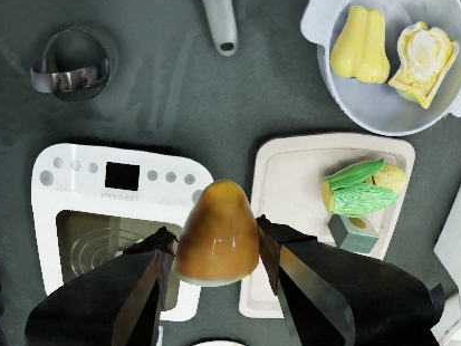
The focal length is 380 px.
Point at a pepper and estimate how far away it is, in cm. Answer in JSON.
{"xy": [368, 37], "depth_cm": 24.8}
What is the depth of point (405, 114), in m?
0.27
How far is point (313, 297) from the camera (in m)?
0.09
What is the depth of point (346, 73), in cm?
25.9
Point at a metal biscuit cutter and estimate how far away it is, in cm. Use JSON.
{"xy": [66, 89], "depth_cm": 21.8}
